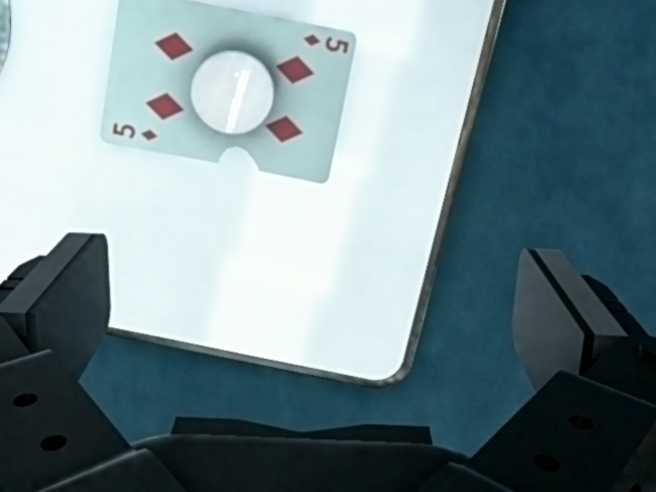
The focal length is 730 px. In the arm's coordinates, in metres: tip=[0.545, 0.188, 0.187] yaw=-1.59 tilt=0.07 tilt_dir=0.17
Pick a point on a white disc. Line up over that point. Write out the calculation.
White disc: pixel (230, 100)
Going straight down, the gripper lands at: (322, 161)
Offset right in the image ~ -0.031 m
Offset up in the image ~ 0.023 m
Image right, in the arm's axes = (cos(yaw), sin(yaw)) = (cos(-1.59), sin(-1.59)) = (-0.019, -1.000)
Image up, in the arm's axes = (-sin(yaw), cos(yaw)) = (1.000, -0.019)
Move = offset right * image right + offset up * image up = -0.031 * (-0.019, -1.000) + 0.023 * (1.000, -0.019) = (0.024, 0.031) m
New position = tip + move = (0.545, 0.188) + (0.024, 0.031) = (0.569, 0.219) m
Distance to move = sqrt(0.024**2 + 0.031**2) = 0.039 m
Already lined up (within 0.02 m)? 0.039 >= 0.02, so no
